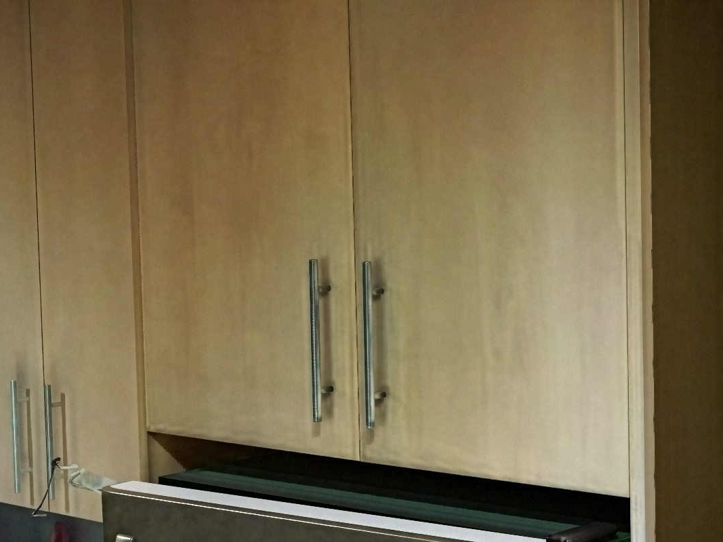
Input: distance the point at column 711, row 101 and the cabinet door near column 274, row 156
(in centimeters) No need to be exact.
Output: 58
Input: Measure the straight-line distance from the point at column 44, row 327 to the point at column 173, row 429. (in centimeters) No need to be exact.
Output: 91
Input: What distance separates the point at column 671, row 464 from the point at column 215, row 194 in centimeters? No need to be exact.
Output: 74
